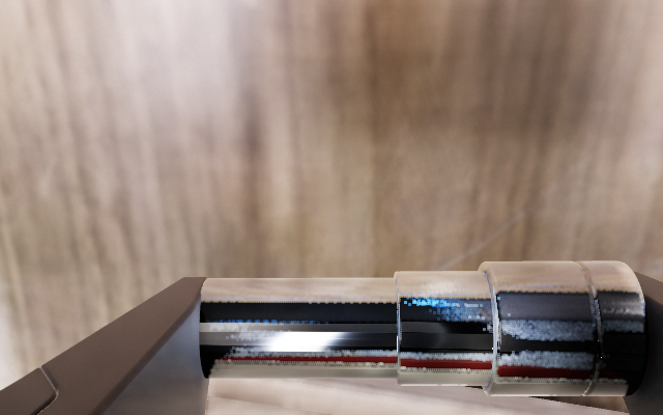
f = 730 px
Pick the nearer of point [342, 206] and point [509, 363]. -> Point [509, 363]
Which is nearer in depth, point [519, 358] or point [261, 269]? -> Point [519, 358]
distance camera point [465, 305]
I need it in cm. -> 9.6 centimetres
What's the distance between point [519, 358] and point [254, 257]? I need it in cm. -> 8.2 centimetres
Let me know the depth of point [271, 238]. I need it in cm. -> 16.2 centimetres
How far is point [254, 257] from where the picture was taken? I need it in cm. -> 16.4 centimetres
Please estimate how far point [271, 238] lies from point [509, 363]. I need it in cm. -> 7.8 centimetres
